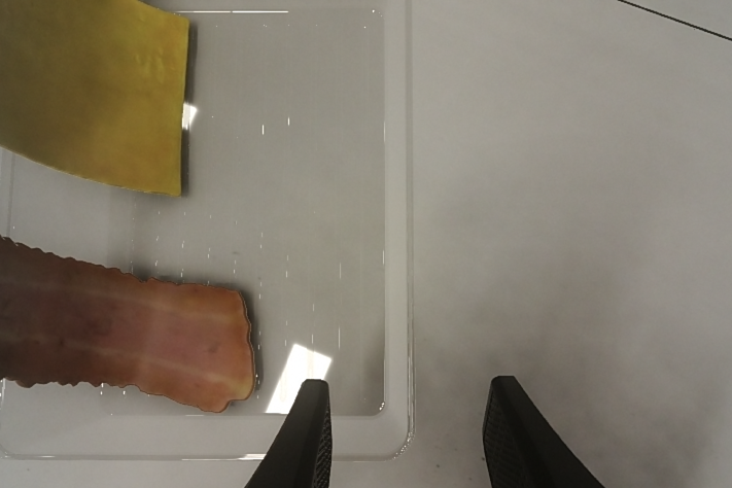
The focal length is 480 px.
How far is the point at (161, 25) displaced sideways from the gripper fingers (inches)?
Close to 3.9in left.
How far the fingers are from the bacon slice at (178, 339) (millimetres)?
The gap is 113mm.
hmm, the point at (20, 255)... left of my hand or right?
The answer is left.
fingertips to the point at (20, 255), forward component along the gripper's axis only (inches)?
1.9in from the fingertips.
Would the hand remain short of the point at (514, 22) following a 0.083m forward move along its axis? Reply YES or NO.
YES
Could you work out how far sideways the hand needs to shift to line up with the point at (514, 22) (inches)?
2.1in right or so.
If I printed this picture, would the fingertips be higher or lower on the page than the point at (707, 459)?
The fingertips are higher in the picture.
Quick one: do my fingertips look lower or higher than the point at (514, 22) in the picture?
The fingertips are lower in the picture.
